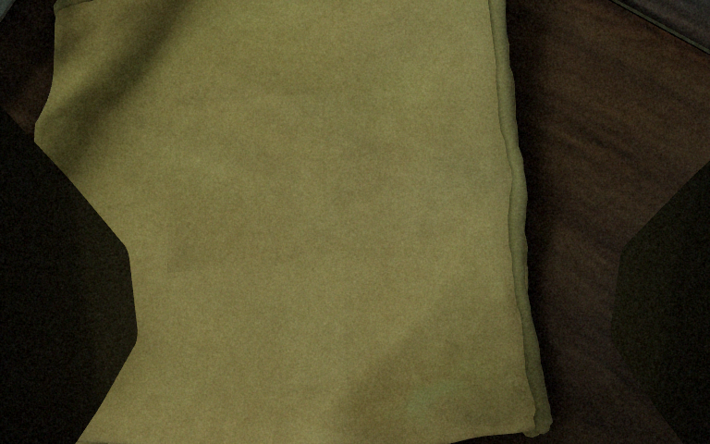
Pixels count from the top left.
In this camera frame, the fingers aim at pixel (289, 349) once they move down.
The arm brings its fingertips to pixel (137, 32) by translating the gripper 5 centimeters left, 2 centimeters up and 9 centimeters forward.
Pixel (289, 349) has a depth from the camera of 13 centimeters.
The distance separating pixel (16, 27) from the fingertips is 13 centimeters.
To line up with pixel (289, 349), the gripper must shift left.
